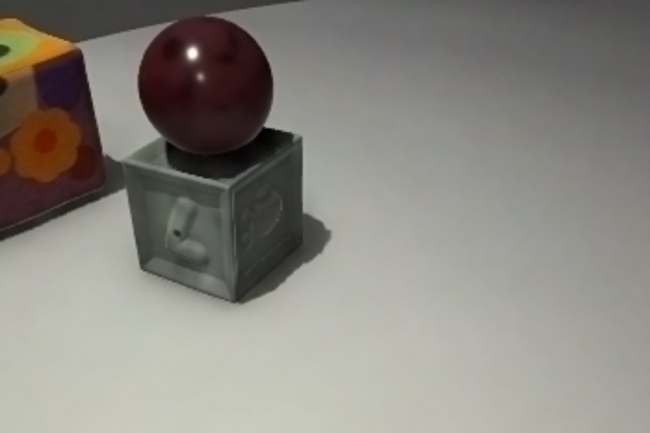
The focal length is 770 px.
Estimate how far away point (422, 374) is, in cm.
27.6
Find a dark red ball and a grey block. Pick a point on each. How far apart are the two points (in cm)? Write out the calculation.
Dark red ball: at (229, 75), depth ≈ 27.7 cm
Grey block: at (179, 212), depth ≈ 31.0 cm
Gap in the image plane ≈ 5.0 cm
Depth gap = 31.0 − 27.7 = 3.3 cm
Total distance = √(gap in the image plane² + depth gap²) = √(5.0² + 3.3²) = 6.0 cm
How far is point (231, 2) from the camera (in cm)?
117.5
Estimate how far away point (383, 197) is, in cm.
38.1
